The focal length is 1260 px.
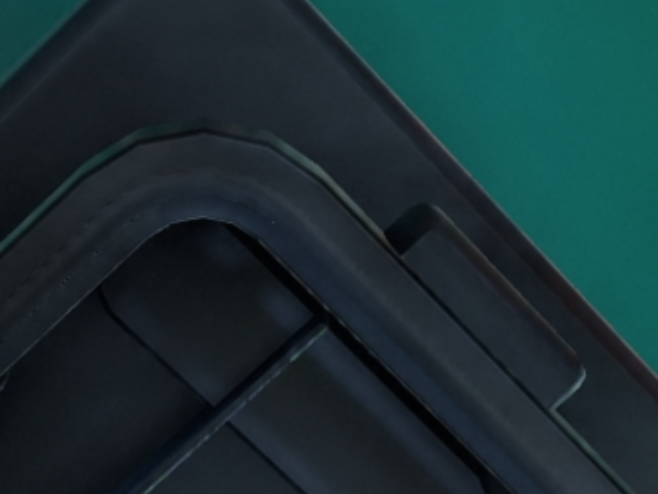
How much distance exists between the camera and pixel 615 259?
0.27 m

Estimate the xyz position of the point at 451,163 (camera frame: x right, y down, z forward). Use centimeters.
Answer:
(1.4, -0.9, 14.0)

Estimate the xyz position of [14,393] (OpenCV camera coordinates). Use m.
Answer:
(-0.030, 0.014, 0.123)

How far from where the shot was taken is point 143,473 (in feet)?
0.41

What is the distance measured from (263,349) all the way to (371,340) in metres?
0.03

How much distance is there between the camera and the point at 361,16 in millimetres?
243

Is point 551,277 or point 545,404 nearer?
point 545,404

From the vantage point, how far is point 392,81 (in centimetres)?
24.4

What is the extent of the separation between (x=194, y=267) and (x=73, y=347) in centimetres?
1.5

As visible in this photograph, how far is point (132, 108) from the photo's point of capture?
5.11 inches

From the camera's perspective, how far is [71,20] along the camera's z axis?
128mm

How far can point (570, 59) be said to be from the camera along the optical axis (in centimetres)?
26.4

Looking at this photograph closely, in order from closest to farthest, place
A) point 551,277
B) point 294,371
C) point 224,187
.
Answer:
point 224,187 → point 294,371 → point 551,277

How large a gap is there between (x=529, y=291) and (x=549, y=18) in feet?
0.43

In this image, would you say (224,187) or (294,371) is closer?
(224,187)

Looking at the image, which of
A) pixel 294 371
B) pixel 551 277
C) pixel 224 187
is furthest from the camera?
pixel 551 277

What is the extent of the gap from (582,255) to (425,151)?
130 millimetres

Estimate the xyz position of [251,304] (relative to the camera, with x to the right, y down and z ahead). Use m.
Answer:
(-0.007, 0.005, 0.121)

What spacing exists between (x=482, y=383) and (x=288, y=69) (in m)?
0.05

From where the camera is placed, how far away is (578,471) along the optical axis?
0.10 metres

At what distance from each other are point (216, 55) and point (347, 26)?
0.11 m

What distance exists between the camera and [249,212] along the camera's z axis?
0.09 metres
